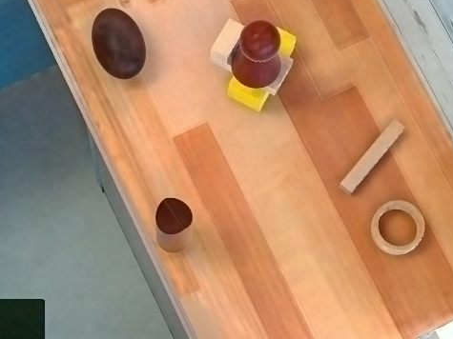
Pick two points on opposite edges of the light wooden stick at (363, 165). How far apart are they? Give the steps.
Physical size ≈ 7.1 cm
Opposite edges: (343, 190), (400, 122)
Size in the image = √((400 − 343)² + (190 − 122)²) = 89 px
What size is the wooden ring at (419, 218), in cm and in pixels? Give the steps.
Physical size ≈ 4.2 cm
Opposite edges: (397, 199), (397, 254)
Size in the image = 254 − 199 = 55 px
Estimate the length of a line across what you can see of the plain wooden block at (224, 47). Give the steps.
Physical size ≈ 3.8 cm
Opposite edges: (220, 65), (232, 19)
Size in the image = √((232 − 220)² + (65 − 19)²) = 48 px
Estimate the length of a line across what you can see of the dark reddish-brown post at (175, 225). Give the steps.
Physical size ≈ 2.7 cm
Opposite edges: (155, 225), (192, 225)
Size in the image = 192 − 155 = 37 px
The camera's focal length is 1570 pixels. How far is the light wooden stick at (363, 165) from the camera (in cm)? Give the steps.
Distance = focal length × physical size ÷ size in the image = 1570 × 7.1 ÷ 89 = 125.2 cm
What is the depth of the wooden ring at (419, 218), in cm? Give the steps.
Distance = focal length × physical size ÷ size in the image = 1570 × 4.2 ÷ 55 = 119.9 cm
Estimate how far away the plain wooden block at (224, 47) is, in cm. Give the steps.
Distance = focal length × physical size ÷ size in the image = 1570 × 3.8 ÷ 48 = 124.3 cm
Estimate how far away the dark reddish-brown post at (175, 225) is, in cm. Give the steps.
Distance = focal length × physical size ÷ size in the image = 1570 × 2.7 ÷ 37 = 114.6 cm
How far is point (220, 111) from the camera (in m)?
1.229
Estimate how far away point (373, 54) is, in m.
1.259
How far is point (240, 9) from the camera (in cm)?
125.8
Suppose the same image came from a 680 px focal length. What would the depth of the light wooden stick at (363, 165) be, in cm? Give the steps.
Distance = focal length × physical size ÷ size in the image = 680 × 7.1 ÷ 89 = 54.2 cm
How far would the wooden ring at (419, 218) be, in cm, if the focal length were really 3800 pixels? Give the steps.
Distance = focal length × physical size ÷ size in the image = 3800 × 4.2 ÷ 55 = 290.2 cm
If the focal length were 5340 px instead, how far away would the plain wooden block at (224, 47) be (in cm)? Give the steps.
Distance = focal length × physical size ÷ size in the image = 5340 × 3.8 ÷ 48 = 422.8 cm
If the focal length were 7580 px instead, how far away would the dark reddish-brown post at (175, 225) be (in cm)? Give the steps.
Distance = focal length × physical size ÷ size in the image = 7580 × 2.7 ÷ 37 = 553.1 cm
